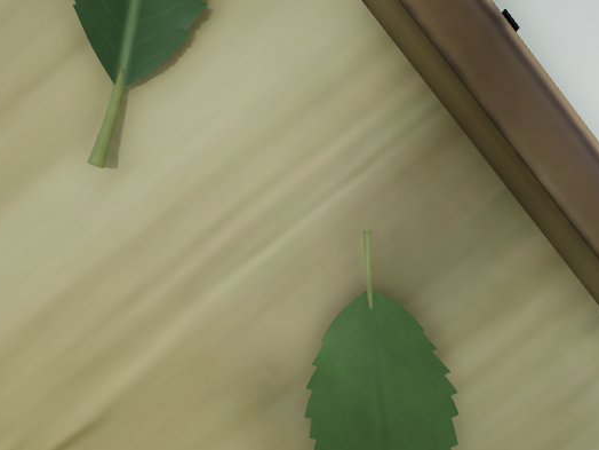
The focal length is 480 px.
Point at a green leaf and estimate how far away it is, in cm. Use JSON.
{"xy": [365, 383], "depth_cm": 13.2}
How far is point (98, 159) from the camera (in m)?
0.127
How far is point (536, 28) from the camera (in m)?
0.106
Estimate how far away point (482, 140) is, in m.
0.120
